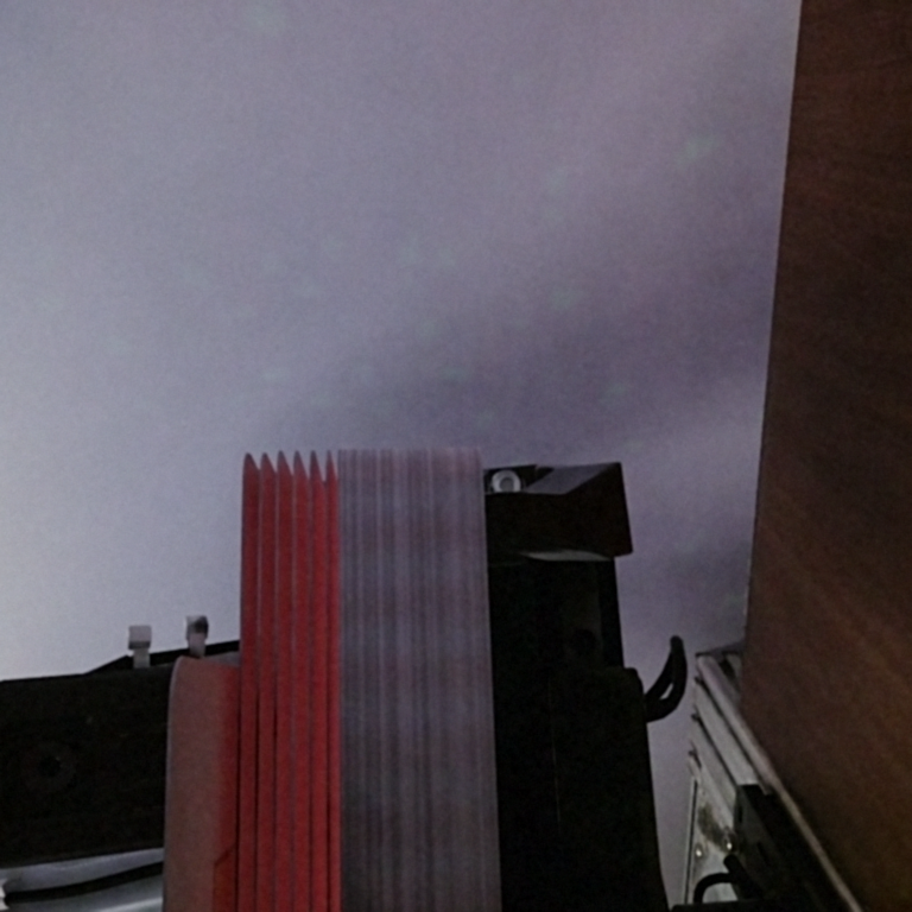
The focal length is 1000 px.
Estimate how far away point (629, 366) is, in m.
0.626
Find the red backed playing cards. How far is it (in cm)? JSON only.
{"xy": [425, 596], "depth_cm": 8.7}
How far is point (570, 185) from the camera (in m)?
0.589
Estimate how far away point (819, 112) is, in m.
0.477
